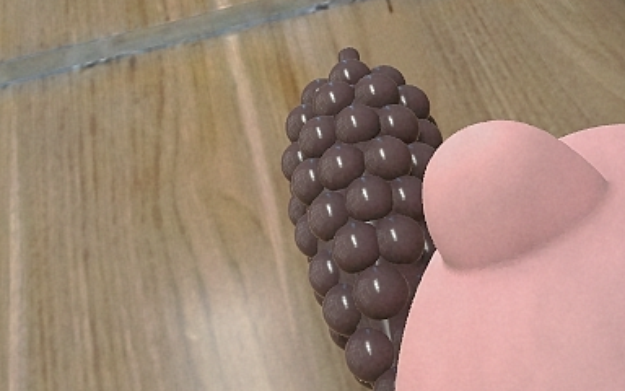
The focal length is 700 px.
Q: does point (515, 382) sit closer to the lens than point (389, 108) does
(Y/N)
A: Y
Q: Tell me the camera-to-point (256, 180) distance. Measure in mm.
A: 311
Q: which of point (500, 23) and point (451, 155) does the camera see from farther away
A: point (500, 23)
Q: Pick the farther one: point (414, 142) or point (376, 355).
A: point (414, 142)
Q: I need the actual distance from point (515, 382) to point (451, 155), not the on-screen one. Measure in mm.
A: 49
